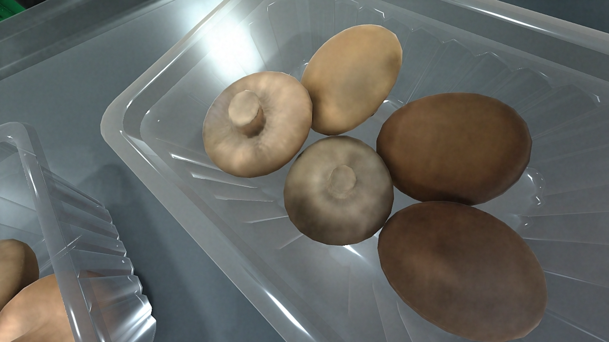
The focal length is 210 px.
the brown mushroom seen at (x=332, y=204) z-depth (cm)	7.8
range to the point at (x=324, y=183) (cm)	8.0
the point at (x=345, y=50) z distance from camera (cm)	7.5
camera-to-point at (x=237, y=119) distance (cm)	7.1
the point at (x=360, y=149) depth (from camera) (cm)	8.1
